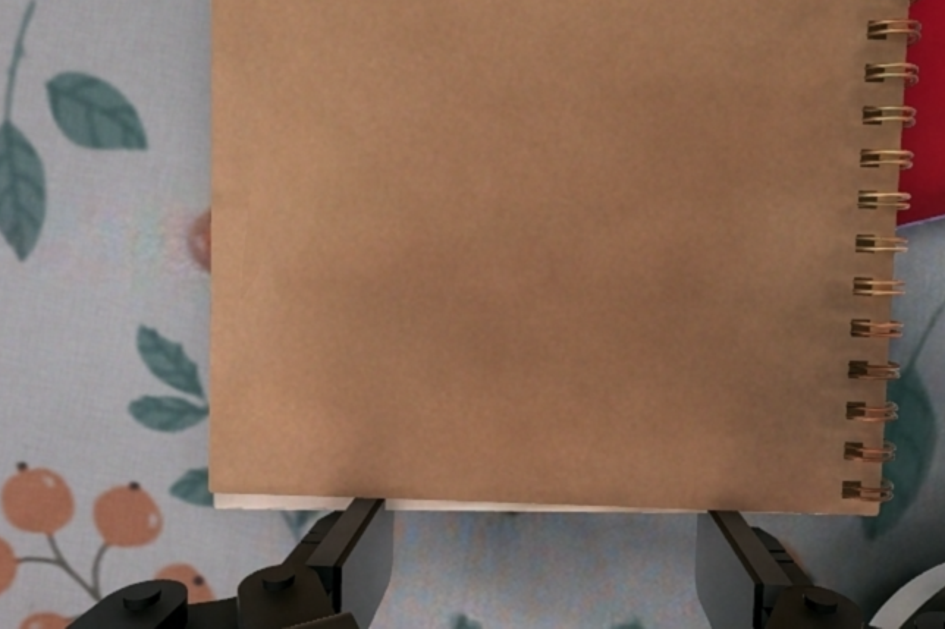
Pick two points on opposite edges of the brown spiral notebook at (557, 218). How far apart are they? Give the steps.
Actual size ≈ 14.6 cm
Opposite edges: (211, 216), (896, 220)
Size in pixels = sqrt((896 - 211)^2 + (220 - 216)^2) = 685 px
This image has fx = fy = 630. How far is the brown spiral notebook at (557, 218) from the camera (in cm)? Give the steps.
Distance = focal length * actual size / size in pixels = 630 * 14.6 / 685 = 13.4 cm
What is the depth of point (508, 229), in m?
0.134
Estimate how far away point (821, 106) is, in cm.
13.3
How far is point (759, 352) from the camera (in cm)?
13.4
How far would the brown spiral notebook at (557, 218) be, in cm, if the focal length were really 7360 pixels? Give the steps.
Distance = focal length * actual size / size in pixels = 7360 * 14.6 / 685 = 156.9 cm
